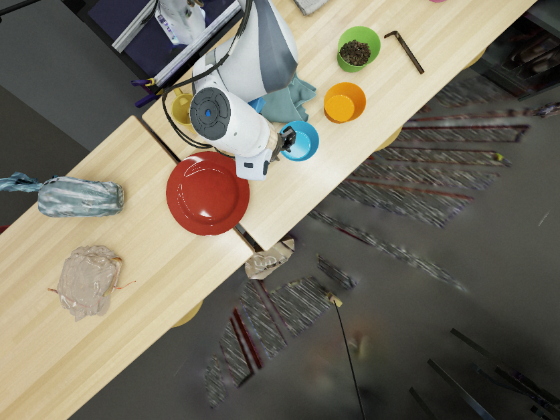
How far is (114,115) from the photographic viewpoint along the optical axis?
1465mm

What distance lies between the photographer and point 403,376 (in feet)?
5.673

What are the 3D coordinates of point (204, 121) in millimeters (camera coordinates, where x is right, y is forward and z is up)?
(-113, 279, 128)

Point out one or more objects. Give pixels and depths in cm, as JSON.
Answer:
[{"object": "green bowl", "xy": [359, 31], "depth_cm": 61.1}, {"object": "bread bag", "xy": [90, 198], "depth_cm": 51.7}, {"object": "red plate", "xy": [216, 191], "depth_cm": 63.2}, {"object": "orange bowl", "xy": [339, 109], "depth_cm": 65.1}]

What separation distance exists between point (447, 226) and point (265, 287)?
4.692 feet

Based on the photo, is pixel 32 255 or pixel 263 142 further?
pixel 32 255

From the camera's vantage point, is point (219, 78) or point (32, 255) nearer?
point (219, 78)

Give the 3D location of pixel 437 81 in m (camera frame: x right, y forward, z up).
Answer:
(0.466, 0.670, 0.393)

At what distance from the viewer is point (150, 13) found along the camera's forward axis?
75.1 cm

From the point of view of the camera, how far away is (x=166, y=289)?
64.1cm

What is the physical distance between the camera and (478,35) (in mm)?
671

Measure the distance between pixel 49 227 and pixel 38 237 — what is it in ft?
0.166

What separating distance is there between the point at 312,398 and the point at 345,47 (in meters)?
2.161

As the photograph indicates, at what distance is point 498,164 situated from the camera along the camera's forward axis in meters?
1.721

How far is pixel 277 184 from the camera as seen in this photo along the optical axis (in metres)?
0.651

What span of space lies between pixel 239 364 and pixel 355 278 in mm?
1087

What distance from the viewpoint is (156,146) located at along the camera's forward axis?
0.618 m

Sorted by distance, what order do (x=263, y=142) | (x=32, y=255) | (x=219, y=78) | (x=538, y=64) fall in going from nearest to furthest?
(x=219, y=78)
(x=263, y=142)
(x=32, y=255)
(x=538, y=64)
